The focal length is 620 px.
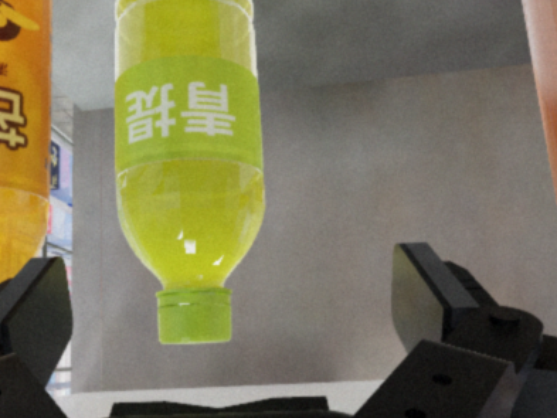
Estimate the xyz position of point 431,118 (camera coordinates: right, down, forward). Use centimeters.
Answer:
(11.9, -7.1, 49.4)

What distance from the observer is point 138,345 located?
1.540 feet

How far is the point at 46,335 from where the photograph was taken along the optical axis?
0.426 ft

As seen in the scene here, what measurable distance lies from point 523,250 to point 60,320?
1.308ft

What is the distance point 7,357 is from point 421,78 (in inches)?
18.11

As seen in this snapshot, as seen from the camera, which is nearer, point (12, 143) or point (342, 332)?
point (12, 143)

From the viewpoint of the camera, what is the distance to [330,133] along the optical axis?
49.7cm

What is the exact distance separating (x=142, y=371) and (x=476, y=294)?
38.2 centimetres

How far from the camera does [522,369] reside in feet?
0.30

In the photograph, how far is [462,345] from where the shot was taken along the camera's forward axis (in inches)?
3.89

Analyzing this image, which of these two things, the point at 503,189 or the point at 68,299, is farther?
the point at 503,189

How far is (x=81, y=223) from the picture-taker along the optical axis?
49.4 cm

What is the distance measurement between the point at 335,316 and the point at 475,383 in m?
0.39

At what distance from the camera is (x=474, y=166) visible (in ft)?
1.58

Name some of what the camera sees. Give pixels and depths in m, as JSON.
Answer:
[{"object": "lime green bottle", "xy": [217, 140], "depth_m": 0.242}]

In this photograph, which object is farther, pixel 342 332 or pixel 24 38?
pixel 342 332

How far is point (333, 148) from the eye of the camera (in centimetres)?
49.4

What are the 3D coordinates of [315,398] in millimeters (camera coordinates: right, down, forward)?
(5, 27, 89)
